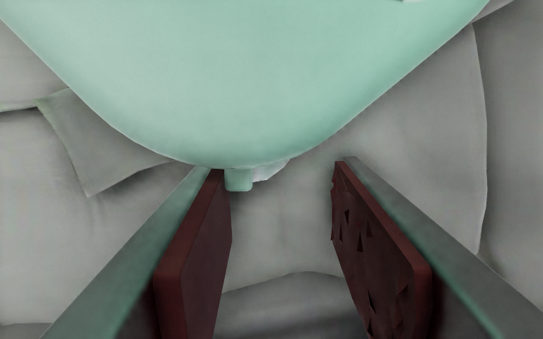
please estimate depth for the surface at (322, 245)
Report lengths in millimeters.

87

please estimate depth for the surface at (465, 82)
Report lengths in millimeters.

76

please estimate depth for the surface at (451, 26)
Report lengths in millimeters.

44

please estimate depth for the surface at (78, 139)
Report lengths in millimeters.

70

